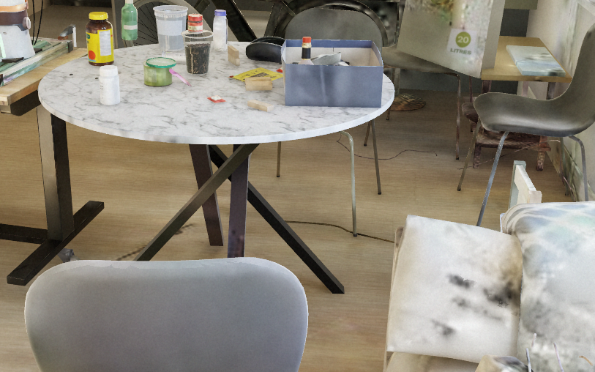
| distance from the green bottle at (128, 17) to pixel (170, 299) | 1.51 m |
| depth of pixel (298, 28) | 3.41 m |
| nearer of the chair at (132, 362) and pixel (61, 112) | The chair at (132, 362) |
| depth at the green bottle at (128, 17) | 2.59 m |
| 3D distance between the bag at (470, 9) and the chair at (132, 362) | 2.76 m |
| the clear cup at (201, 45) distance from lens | 2.45 m |
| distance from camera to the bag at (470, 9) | 3.67 m |
